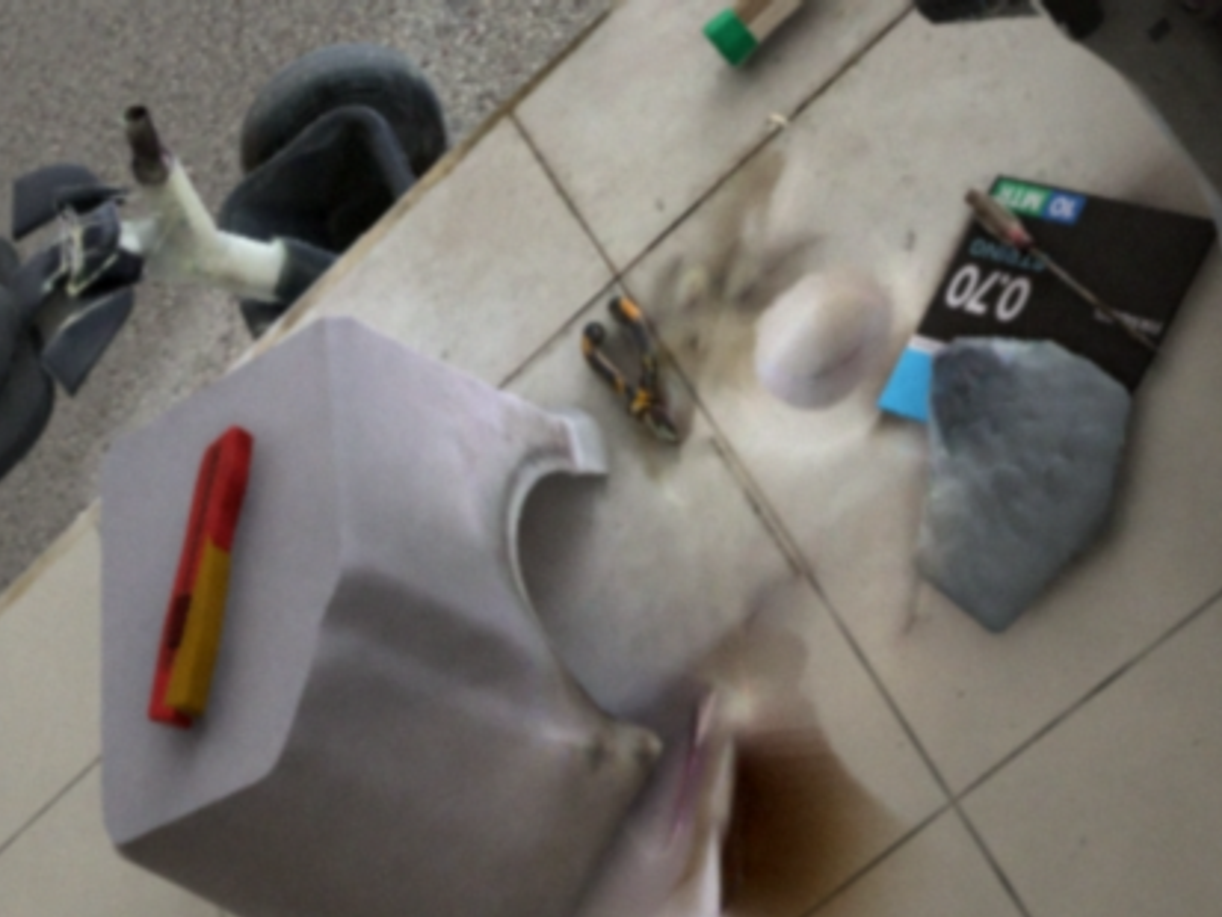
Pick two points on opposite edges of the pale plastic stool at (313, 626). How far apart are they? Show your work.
True span ≈ 30.5 cm
Endpoints: (101, 512), (632, 797)
Apparent span = √((632 − 101)² + (797 − 512)²) = 603 px
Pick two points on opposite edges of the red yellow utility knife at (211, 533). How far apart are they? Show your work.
True span ≈ 15.1 cm
Endpoints: (173, 727), (233, 426)
Apparent span = √((233 − 173)² + (727 − 426)²) = 307 px
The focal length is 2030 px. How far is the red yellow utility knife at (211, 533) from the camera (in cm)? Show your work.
Depth = focal length × true span / apparent span = 2030 × 15.1 / 307 = 99.8 cm
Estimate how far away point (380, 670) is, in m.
0.923
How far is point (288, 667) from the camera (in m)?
0.910
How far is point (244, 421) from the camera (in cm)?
99.5
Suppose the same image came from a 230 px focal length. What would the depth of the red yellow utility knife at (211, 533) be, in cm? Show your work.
Depth = focal length × true span / apparent span = 230 × 15.1 / 307 = 11.3 cm
